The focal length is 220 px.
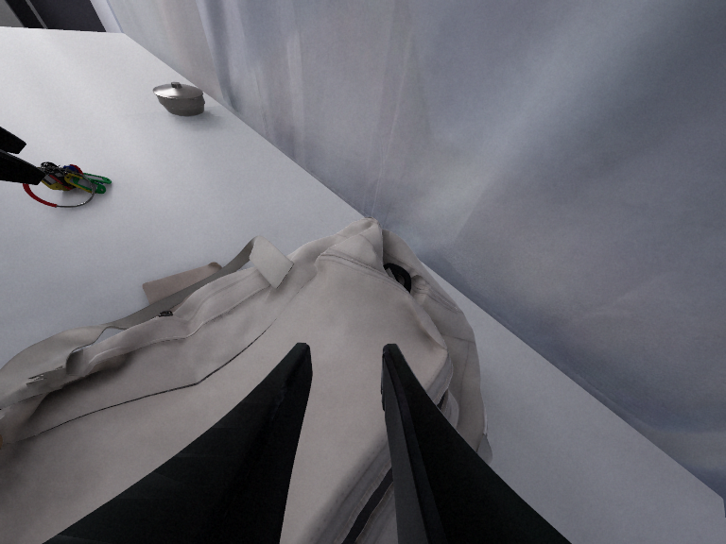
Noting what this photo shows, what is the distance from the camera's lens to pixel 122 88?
31.08 inches

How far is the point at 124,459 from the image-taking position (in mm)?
143

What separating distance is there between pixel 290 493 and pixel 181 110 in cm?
101.8

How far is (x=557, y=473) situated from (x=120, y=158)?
41.47 inches

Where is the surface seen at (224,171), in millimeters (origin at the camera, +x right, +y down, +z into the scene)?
(-365, -265, 583)

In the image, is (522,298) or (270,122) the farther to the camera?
(270,122)

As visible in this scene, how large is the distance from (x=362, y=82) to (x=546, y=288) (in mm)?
503

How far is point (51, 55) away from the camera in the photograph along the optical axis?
87.1cm

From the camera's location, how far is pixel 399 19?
33.2cm

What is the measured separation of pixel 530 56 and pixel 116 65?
4.906ft

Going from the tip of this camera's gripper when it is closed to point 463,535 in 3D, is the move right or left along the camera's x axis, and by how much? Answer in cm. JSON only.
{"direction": "right", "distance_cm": 2.0}

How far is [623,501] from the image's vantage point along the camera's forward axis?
0.285 metres

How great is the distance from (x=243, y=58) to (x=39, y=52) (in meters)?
0.969

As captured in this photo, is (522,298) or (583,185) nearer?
(583,185)

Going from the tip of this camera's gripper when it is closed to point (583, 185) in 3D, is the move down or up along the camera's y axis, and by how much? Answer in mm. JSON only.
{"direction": "up", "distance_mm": 147}

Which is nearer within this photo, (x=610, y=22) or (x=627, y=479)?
(x=610, y=22)

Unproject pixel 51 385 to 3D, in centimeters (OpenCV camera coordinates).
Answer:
(-24.3, 8.9, 17.2)

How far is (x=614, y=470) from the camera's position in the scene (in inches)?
11.99

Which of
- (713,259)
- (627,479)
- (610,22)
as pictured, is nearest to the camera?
(610,22)

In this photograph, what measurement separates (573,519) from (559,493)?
0.077ft

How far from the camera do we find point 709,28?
0.604 ft

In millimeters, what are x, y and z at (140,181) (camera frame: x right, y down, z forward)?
(-513, -208, 510)

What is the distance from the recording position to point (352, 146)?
524 mm

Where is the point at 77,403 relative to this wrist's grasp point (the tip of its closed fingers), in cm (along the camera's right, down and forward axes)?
(-22.2, 6.8, 8.1)

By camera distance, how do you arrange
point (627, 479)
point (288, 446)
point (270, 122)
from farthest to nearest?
point (270, 122) > point (627, 479) > point (288, 446)

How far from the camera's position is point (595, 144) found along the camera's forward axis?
25.7 cm

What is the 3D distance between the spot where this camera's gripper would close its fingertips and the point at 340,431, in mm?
62
